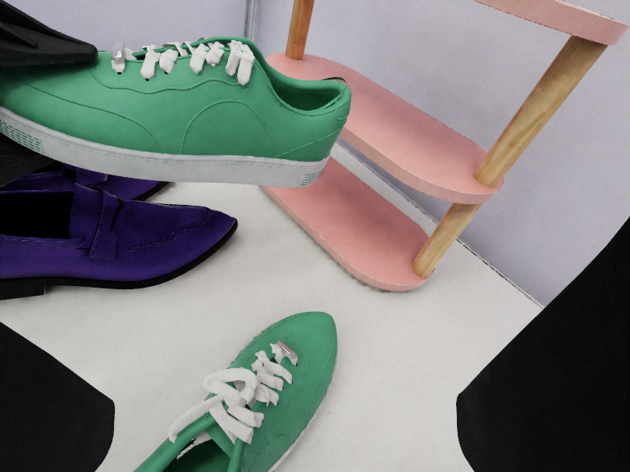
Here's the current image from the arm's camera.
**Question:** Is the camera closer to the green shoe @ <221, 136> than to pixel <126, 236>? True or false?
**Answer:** True

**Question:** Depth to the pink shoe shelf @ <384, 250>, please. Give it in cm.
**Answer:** 50.2 centimeters

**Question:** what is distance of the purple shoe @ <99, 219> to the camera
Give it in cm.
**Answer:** 34.2 centimeters

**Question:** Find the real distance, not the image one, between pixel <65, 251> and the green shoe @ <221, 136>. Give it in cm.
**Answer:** 21.4 centimeters

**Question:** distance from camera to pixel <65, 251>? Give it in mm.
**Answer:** 328 millimeters

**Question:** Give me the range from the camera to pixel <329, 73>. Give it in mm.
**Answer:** 514 millimeters

